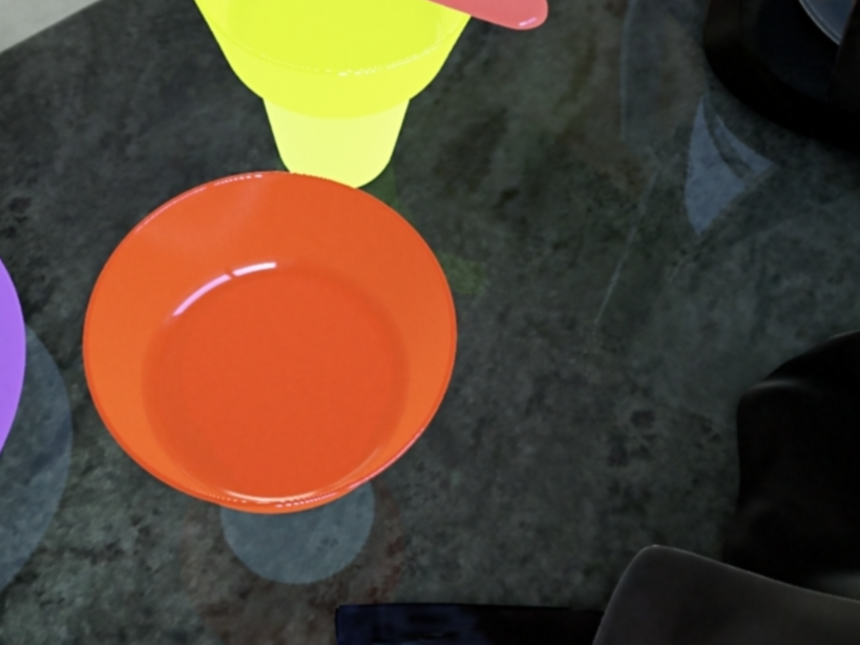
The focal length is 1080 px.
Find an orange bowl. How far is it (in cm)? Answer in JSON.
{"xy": [295, 276], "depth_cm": 41.0}
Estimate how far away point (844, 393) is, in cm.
47.5
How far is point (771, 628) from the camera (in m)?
0.30
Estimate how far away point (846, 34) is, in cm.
49.6
